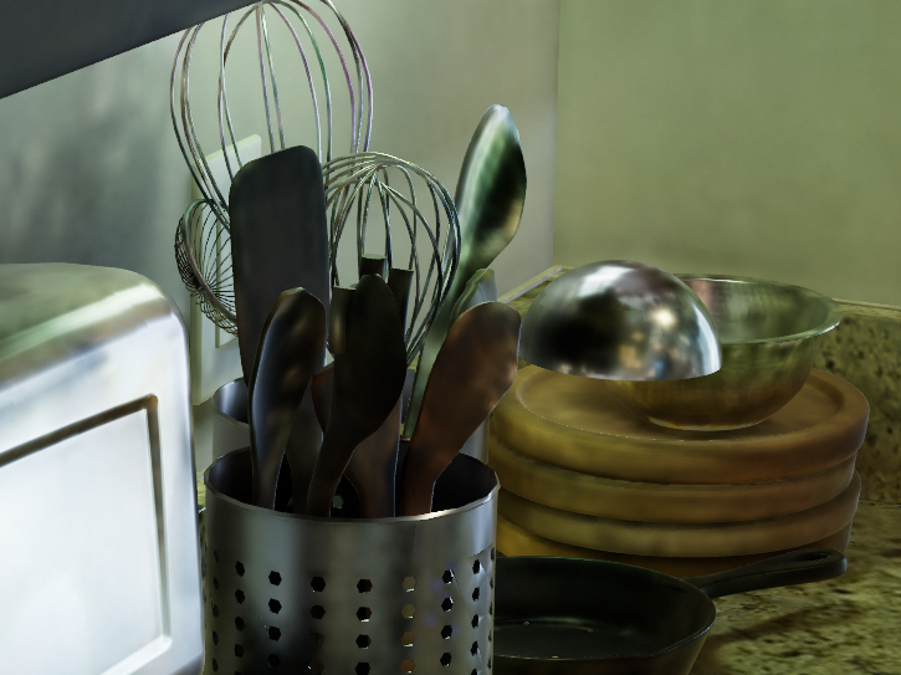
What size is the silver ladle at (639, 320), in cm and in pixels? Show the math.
Real span ≈ 8.1 cm
Edge pixels: (524, 316), (714, 323)
Span in the image = √((714 - 524)² + (323 - 316)²) = 190 px
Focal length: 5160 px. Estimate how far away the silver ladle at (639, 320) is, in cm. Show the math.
Distance = focal length × real span / span in the image = 5160 × 8.1 / 190 = 220.0 cm
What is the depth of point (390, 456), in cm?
213.4
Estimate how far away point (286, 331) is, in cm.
206.9
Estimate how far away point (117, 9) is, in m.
1.377
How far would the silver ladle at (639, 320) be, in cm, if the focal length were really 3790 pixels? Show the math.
Distance = focal length × real span / span in the image = 3790 × 8.1 / 190 = 161.6 cm
